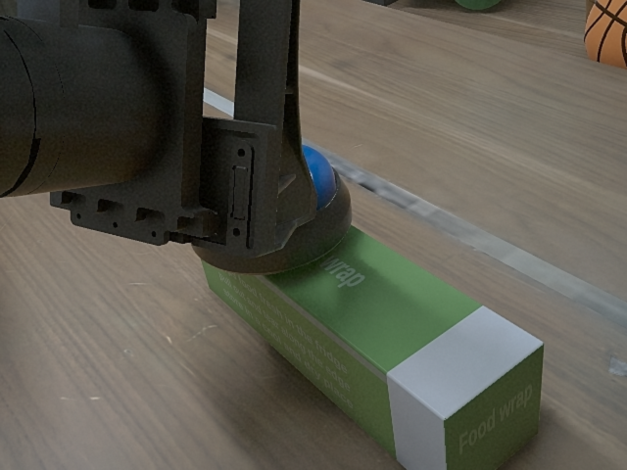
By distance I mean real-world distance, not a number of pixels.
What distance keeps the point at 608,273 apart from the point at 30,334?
34.9 cm

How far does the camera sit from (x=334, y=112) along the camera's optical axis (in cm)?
62.8

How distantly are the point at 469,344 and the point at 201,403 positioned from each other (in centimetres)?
15.1

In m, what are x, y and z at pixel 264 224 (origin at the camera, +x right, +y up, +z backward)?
(-0.018, 0.004, -0.259)

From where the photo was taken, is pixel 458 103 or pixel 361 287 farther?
pixel 458 103

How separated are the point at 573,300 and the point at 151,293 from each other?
25.7 centimetres

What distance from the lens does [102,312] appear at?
443 mm

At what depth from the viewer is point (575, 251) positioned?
0.43m

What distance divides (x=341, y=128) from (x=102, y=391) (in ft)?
1.02

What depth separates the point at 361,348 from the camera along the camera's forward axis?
303 mm

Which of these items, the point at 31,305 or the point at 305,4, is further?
the point at 305,4

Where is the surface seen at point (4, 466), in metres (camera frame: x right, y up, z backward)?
(-0.156, -0.117, -0.354)

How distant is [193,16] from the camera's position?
0.801 feet

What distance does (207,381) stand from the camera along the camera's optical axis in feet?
1.25

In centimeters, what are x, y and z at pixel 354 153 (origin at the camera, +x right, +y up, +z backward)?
(3.3, 6.5, -56.2)

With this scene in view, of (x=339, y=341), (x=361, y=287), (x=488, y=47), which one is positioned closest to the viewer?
(x=339, y=341)

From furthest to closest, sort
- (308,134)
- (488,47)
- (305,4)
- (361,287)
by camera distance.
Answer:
(305,4), (488,47), (308,134), (361,287)

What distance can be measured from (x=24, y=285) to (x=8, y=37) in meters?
0.31

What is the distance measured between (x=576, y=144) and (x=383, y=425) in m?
0.31

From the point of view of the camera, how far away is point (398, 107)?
0.62 metres

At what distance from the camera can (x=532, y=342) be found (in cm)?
29.1

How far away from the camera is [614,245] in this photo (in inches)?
16.73

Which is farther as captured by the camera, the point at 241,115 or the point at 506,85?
the point at 506,85
